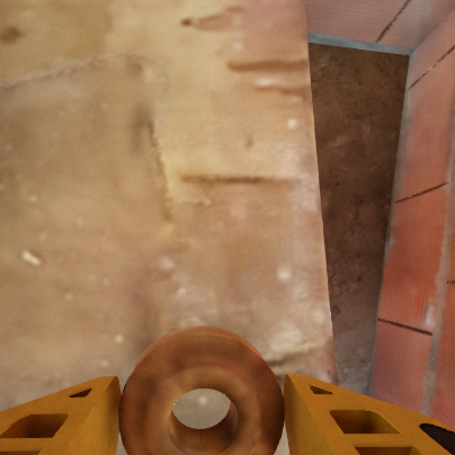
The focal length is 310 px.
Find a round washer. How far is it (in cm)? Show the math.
Pixel: (217, 358)
Edges: (126, 382), (279, 443)
Apparent size = sqrt((279 - 126)^2 + (443 - 382)^2) = 165 px
Physical size: about 4.4 cm
Depth = focal length * physical size / apparent size = 310 * 4.4 / 165 = 8.3 cm
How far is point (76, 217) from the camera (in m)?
0.114
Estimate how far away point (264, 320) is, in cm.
11.4
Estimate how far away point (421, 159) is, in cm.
70.0
